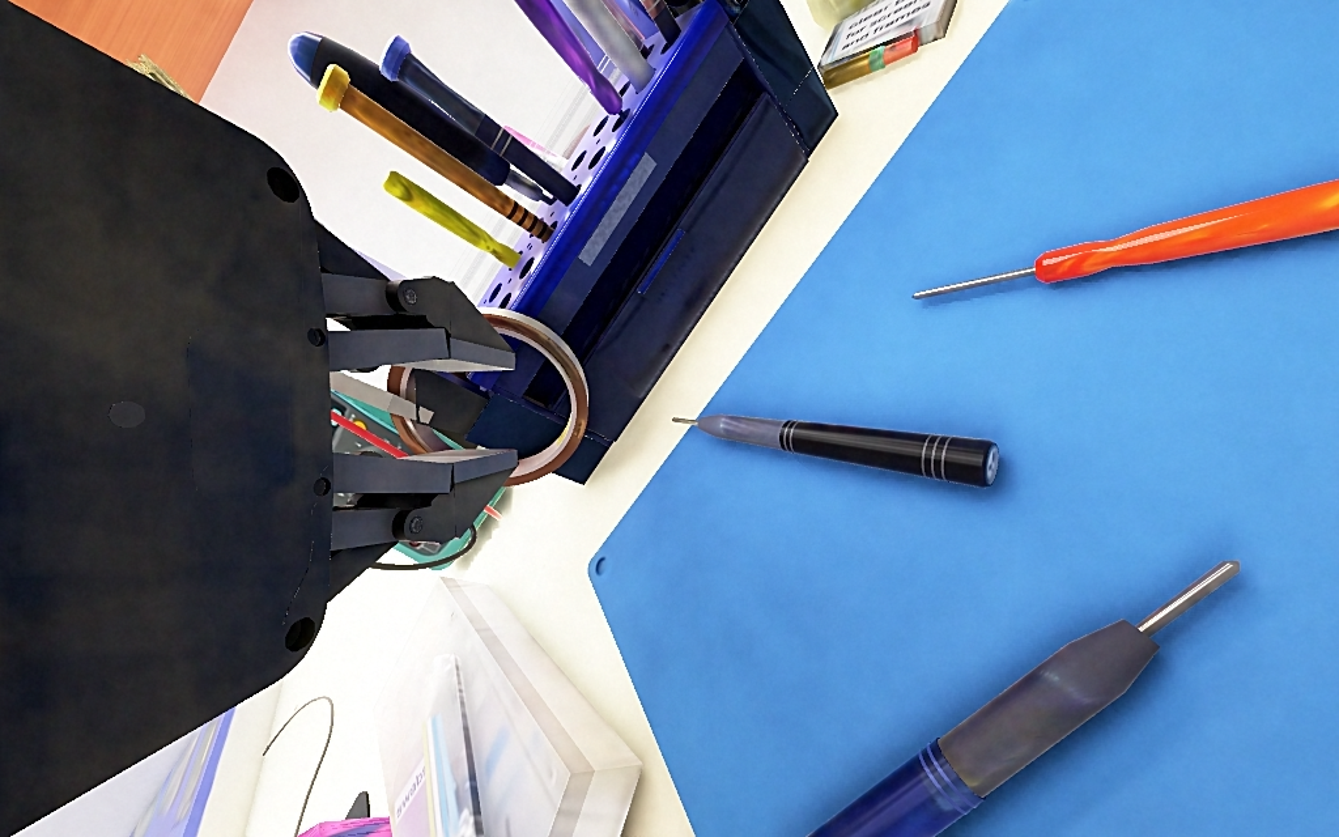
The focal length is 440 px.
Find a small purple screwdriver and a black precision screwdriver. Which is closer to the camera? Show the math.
Small purple screwdriver: at (602, 86), depth: about 18.5 cm
Black precision screwdriver: at (861, 441), depth: about 13.8 cm
Depths: 13.8 < 18.5
Answer: black precision screwdriver
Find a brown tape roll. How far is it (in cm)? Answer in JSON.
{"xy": [515, 327], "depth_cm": 19.1}
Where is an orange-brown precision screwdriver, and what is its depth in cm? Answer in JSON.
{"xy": [349, 98], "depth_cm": 14.9}
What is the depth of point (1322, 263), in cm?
9.5
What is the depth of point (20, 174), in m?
0.041
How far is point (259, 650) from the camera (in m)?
0.061
